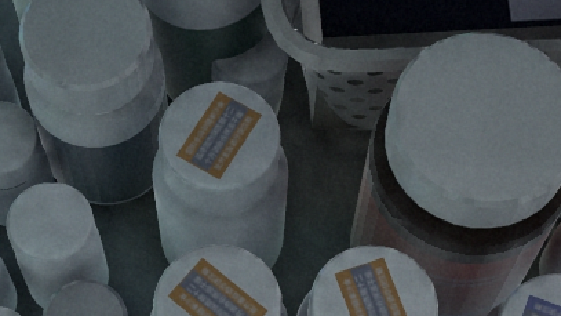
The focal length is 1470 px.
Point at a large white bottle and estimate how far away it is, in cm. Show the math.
Pixel: (239, 202)
Endpoints: (153, 171), (287, 176)
Size in pixels = sqrt((287 - 153)^2 + (176 - 171)^2) = 134 px
Actual size ≈ 4.5 cm
Depth = focal length * actual size / size in pixels = 1470 * 4.5 / 134 = 49.4 cm
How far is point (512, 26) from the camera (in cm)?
49.8
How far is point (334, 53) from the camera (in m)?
0.479
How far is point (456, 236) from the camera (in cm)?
45.3
